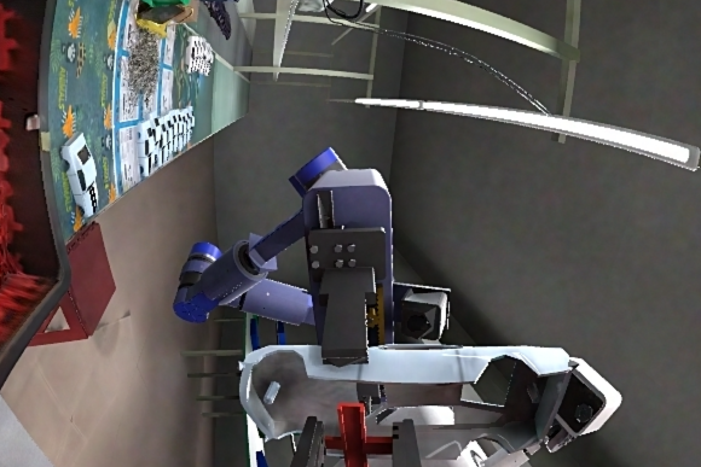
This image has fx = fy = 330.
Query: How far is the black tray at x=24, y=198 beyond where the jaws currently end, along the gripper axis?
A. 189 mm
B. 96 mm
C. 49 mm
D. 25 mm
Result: B
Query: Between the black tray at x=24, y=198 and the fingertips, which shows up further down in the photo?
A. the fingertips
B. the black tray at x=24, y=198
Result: A
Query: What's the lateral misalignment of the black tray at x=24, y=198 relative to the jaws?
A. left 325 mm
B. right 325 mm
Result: A
